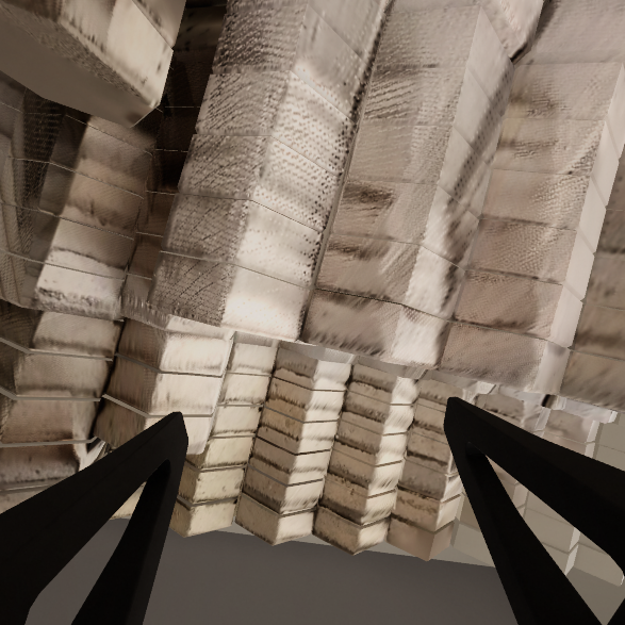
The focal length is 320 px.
Query: Which of the stone column at <554, 206> and the point at <208, 383> is at the front, depth-wise? Answer in JSON.
Result: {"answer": "stone column at <554, 206>"}
Query: distance the point at <375, 343> and the stone column at <554, 206>
Report lengths in cm. A rough figure will do. Answer in JSON.
Result: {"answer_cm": 31}
Query: Estimate the camera's range to the point at <463, 478>. Report lengths in cm. A rough figure will do. Answer in JSON.
Result: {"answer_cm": 10}
